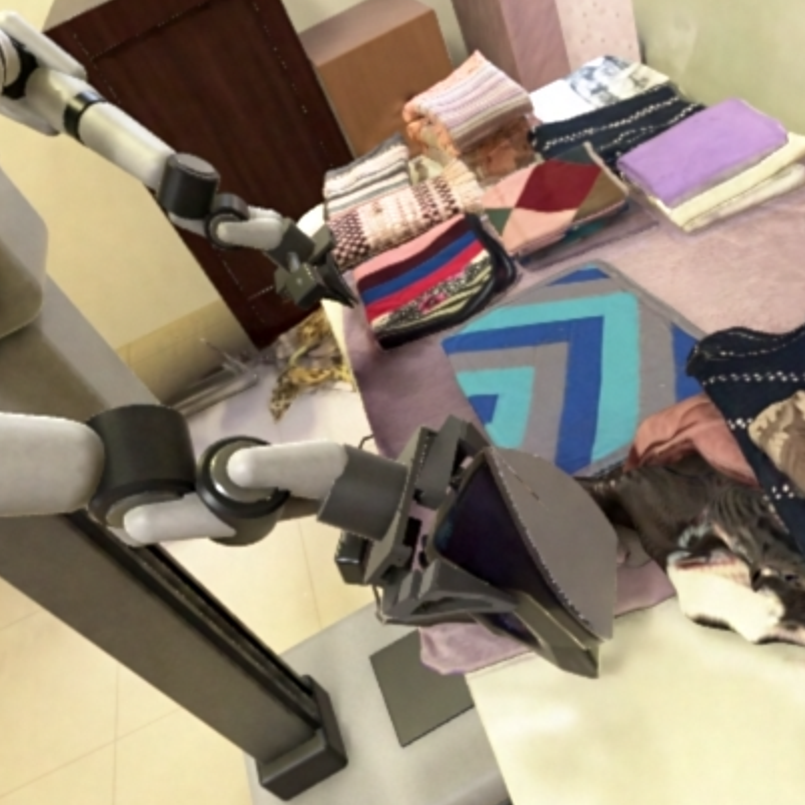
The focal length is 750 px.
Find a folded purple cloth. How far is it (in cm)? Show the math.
Position in the image: (699, 169)
Edge pixels: (641, 186), (769, 116)
Apparent size = √((769 − 641)² + (186 − 116)²) = 146 px
Actual size ≈ 20.1 cm
Depth = focal length × actual size / apparent size = 750 × 20.1 / 146 = 103.3 cm
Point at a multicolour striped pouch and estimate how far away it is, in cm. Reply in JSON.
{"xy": [447, 263], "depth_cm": 117.4}
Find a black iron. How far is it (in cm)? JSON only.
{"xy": [509, 533], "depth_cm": 47.0}
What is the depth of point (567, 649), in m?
0.571
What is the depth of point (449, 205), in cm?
126.3
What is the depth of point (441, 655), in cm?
73.1
